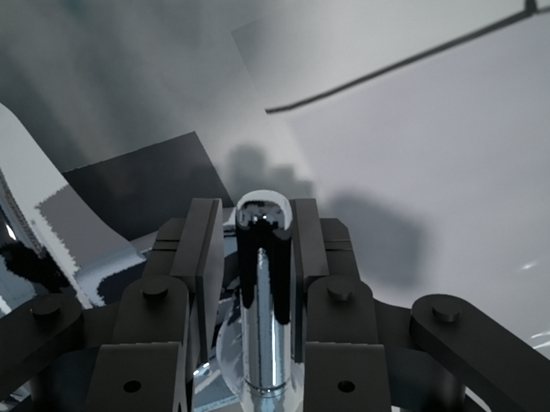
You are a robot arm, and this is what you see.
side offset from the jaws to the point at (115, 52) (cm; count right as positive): -4
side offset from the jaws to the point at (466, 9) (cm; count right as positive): +6
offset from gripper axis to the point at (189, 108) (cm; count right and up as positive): -2, +2
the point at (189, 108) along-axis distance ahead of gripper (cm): 5
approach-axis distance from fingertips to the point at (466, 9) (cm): 5
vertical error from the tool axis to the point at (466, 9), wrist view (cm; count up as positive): +5
